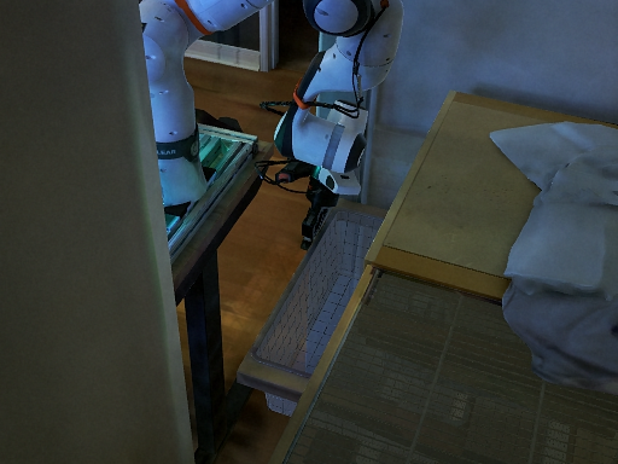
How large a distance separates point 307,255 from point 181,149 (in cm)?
41.4

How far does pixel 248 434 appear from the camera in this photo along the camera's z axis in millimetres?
2120

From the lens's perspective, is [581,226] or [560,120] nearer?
[581,226]

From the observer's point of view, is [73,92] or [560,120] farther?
[560,120]

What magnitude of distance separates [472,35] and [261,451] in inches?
48.68

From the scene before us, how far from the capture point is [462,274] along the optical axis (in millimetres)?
1124

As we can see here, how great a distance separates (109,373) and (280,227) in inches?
79.13

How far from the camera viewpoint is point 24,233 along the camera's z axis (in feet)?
2.154

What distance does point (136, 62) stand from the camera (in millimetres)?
761

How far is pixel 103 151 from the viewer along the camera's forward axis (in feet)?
2.435

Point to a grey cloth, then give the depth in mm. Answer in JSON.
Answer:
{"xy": [587, 324], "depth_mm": 987}

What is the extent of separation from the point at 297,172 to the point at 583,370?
82.7 cm

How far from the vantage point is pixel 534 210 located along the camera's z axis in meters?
1.232

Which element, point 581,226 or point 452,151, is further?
point 452,151

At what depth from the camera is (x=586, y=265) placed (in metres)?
1.062

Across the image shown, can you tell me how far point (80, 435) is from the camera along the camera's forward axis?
0.835m

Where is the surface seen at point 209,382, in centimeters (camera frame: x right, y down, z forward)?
(-23.8, 35.9, 178.8)

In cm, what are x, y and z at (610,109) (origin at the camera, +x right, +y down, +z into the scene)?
(61.7, -25.1, 153.3)
